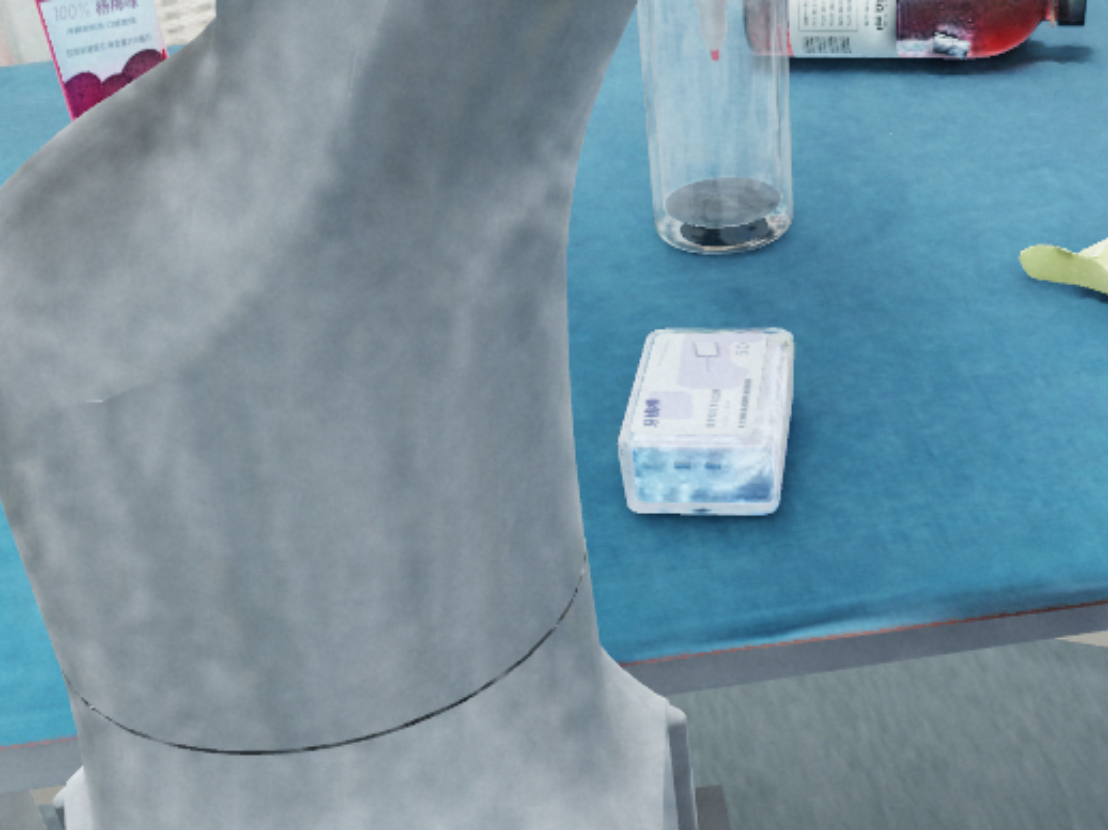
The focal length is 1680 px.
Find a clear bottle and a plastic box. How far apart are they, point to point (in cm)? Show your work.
Clear bottle: pixel (745, 152), depth ≈ 76.0 cm
Plastic box: pixel (672, 426), depth ≈ 61.1 cm
Difference in the image plane ≈ 13.7 cm
Depth difference = 76.0 − 61.1 = 14.9 cm
Distance = √(difference in the image plane² + depth difference²) = √(13.7² + 14.9²) = 20.2 cm
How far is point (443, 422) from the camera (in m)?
0.28
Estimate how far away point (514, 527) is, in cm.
30.4
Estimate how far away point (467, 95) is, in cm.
24.4
